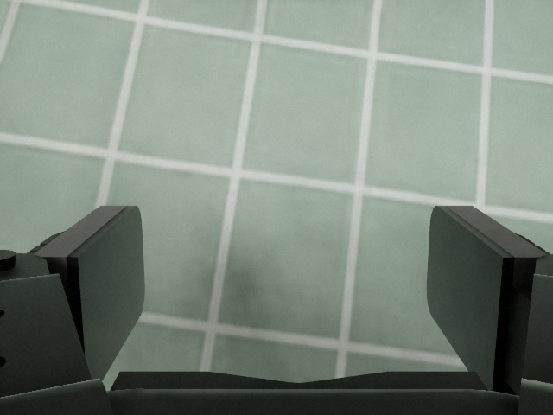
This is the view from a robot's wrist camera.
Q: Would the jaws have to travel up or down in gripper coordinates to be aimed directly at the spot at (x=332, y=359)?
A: Go down.
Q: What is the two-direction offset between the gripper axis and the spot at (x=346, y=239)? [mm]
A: In the end effector's frame, pointing the fingers straight at the spot at (x=346, y=239) calls for a shift of 19 mm to the right and 14 mm down.
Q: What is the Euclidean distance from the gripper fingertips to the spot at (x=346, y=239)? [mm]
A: Looks like 70 mm.
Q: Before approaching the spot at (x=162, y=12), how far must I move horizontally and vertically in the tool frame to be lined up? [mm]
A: You'd move 40 mm to the left and 55 mm up.
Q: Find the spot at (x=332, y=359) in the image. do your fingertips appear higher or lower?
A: The fingertips are higher in the image.
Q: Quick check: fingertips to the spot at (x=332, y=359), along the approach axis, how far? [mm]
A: It's 50 mm.
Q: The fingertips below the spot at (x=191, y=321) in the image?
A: No.
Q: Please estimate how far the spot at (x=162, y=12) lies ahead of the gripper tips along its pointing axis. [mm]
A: 98 mm.
